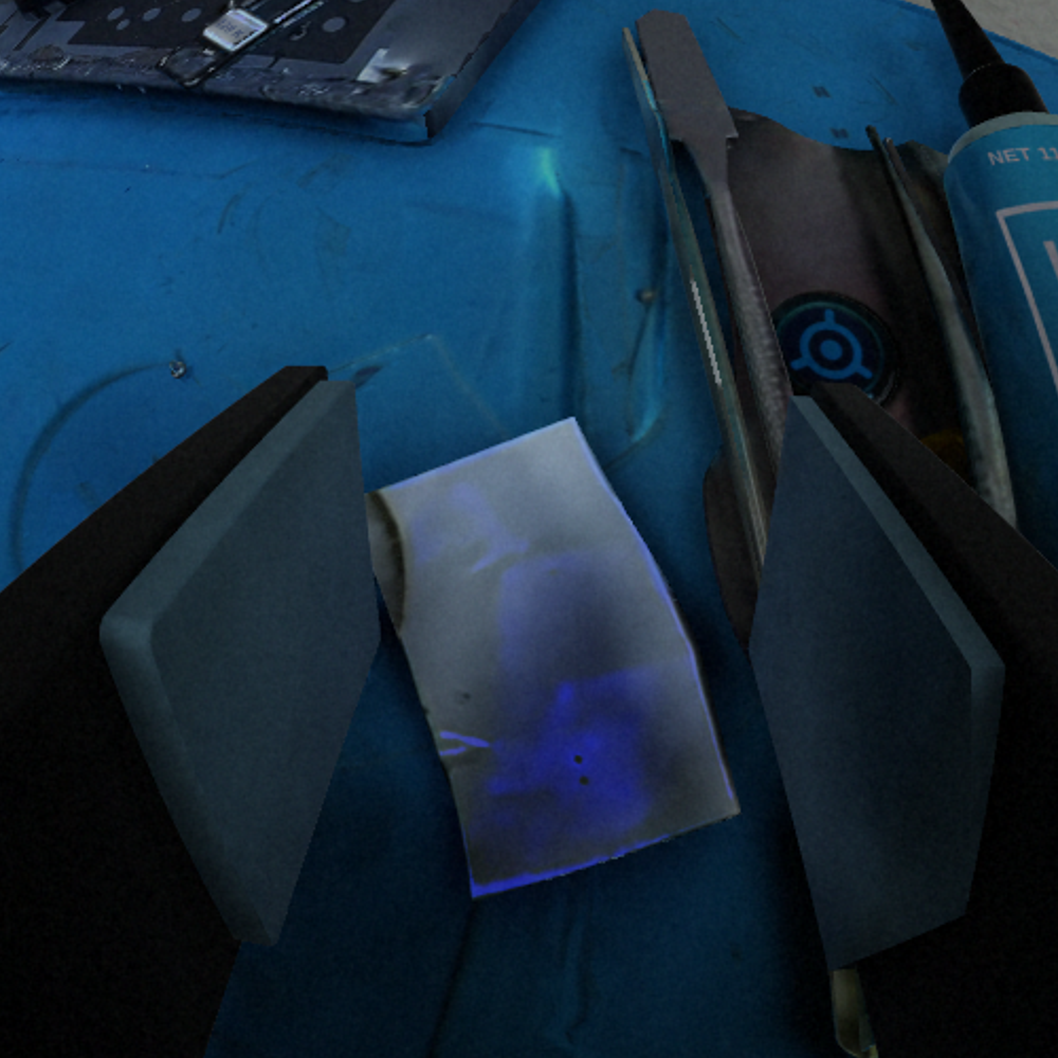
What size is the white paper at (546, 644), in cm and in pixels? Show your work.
Physical size ≈ 4.8 cm
Opposite edges: (488, 448), (611, 859)
Apparent size = √((611 − 488)² + (859 − 448)²) = 429 px
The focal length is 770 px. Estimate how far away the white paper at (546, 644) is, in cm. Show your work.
Depth = focal length × physical size ÷ apparent size = 770 × 4.8 ÷ 429 = 8.6 cm
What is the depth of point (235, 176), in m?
0.110
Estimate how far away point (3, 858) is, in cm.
2.2
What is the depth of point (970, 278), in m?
0.091
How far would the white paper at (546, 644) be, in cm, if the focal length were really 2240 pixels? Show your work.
Depth = focal length × physical size ÷ apparent size = 2240 × 4.8 ÷ 429 = 25.1 cm
